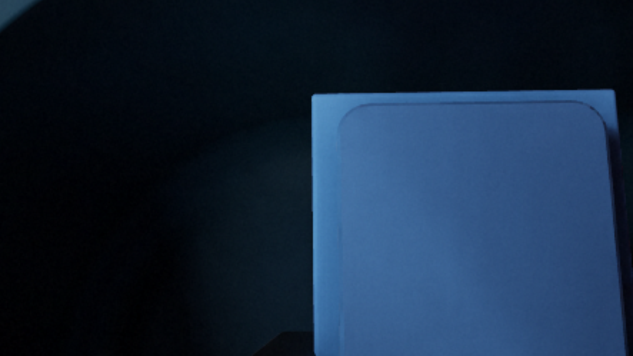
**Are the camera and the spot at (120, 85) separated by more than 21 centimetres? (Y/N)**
N

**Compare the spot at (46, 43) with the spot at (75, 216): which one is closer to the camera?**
spot at (46, 43)

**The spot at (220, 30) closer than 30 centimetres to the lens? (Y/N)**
Y

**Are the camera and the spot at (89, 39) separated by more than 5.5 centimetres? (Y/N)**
Y

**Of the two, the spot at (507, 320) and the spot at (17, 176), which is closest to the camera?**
spot at (507, 320)

